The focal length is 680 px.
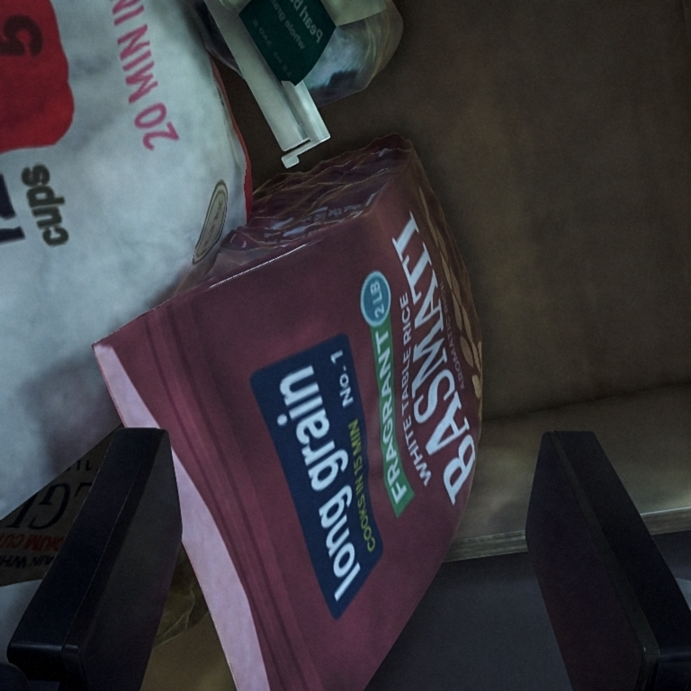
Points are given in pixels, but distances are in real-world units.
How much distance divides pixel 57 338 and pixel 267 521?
7.0cm

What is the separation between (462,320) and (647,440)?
9.9cm

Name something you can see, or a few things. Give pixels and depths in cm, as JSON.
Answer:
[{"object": "basmati rice bag", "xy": [277, 357], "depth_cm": 17.9}]

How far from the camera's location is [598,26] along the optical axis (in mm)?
268

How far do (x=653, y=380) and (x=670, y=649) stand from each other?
11.32 inches

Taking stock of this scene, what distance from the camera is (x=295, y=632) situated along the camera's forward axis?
0.189m

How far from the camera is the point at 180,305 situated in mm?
153

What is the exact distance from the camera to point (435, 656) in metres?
0.269

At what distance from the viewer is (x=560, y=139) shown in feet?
0.950

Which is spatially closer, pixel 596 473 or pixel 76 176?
pixel 596 473

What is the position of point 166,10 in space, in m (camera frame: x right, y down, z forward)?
(-0.054, -0.100, 0.205)

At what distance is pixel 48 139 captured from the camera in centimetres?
16.4

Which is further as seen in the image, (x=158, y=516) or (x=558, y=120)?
(x=558, y=120)

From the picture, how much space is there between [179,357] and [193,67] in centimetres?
10.5

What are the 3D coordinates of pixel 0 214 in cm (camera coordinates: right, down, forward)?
(-7.5, -2.8, 14.8)

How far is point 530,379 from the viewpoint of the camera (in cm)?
34.2

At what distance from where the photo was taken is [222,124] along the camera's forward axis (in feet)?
0.721

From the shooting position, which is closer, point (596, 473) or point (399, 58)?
point (596, 473)
